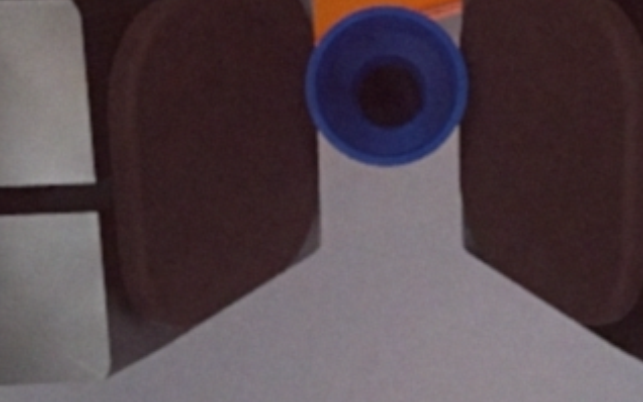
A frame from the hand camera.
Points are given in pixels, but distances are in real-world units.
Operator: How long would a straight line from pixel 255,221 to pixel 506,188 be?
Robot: 2.5 cm
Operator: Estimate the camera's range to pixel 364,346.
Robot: 39.2 cm
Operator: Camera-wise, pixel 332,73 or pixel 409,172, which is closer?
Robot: Pixel 332,73
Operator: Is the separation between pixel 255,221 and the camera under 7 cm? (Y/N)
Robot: N
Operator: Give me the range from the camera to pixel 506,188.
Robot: 12.3 cm
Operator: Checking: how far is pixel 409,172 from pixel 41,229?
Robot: 29.0 cm
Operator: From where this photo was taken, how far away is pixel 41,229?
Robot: 10.6 cm
